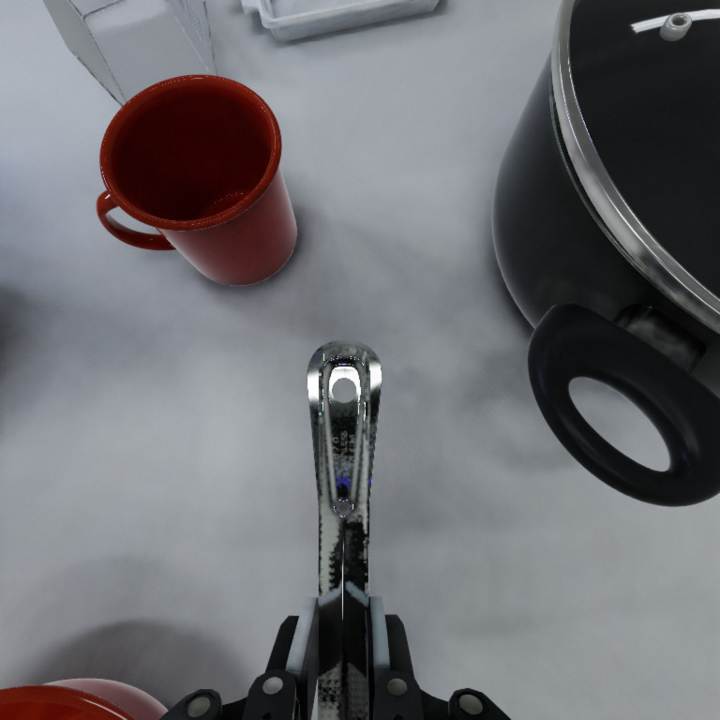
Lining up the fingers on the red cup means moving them 99 millimetres left and 234 millimetres up.
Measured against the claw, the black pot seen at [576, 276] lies right.
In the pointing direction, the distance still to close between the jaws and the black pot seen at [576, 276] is 16 millimetres.
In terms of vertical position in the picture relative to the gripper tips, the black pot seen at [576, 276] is further up.
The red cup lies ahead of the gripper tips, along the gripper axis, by 89 millimetres.
